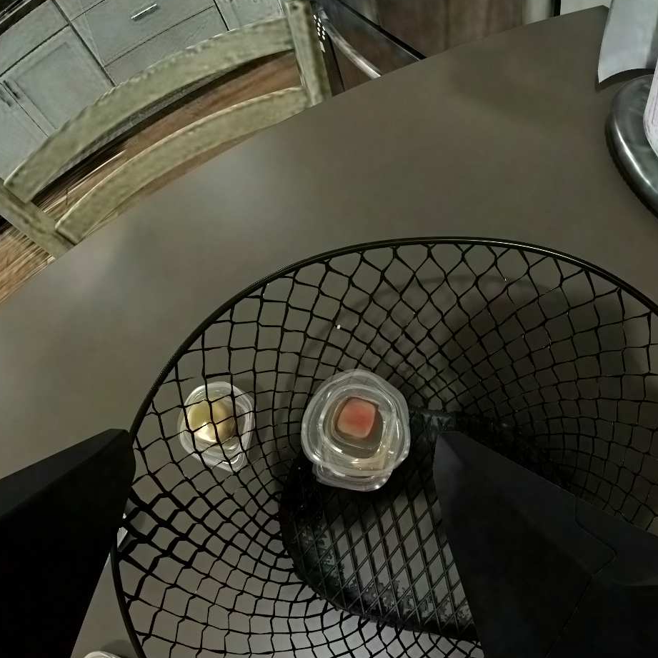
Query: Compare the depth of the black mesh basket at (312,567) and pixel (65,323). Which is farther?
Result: pixel (65,323)
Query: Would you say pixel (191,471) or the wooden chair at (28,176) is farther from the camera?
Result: the wooden chair at (28,176)
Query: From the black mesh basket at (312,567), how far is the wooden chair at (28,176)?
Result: approx. 53.4 centimetres
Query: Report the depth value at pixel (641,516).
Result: approx. 17.4 centimetres
